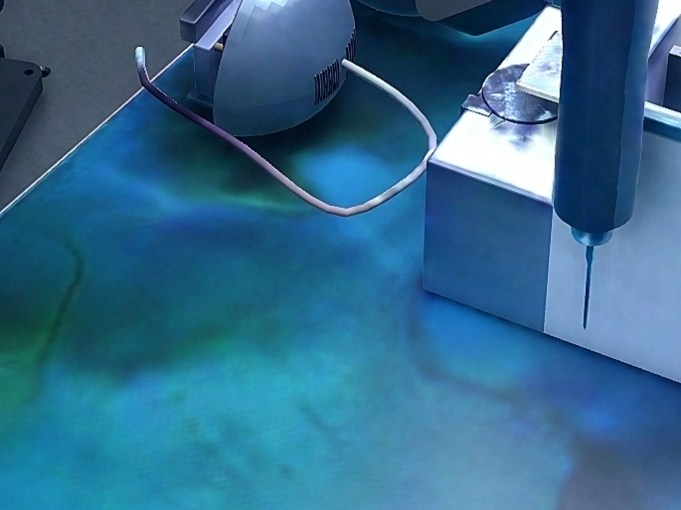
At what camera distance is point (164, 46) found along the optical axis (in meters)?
1.908

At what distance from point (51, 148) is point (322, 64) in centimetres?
57.1

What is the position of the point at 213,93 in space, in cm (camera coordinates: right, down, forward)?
(-6.3, -7.9, 131.1)

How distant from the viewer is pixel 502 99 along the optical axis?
1.212 meters

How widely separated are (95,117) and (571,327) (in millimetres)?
712

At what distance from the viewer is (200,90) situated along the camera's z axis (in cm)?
131.1

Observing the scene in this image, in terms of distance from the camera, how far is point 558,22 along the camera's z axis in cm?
125.7

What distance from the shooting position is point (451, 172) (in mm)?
1181

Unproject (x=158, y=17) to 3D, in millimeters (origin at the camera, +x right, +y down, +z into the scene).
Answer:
(-132, -173, 1932)

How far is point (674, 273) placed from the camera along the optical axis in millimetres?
1153

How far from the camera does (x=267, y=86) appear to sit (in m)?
1.278

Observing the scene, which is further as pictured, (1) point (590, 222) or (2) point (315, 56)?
(2) point (315, 56)

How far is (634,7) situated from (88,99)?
888 millimetres

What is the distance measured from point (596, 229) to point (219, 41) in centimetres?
27.6

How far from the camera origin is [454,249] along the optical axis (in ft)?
3.972
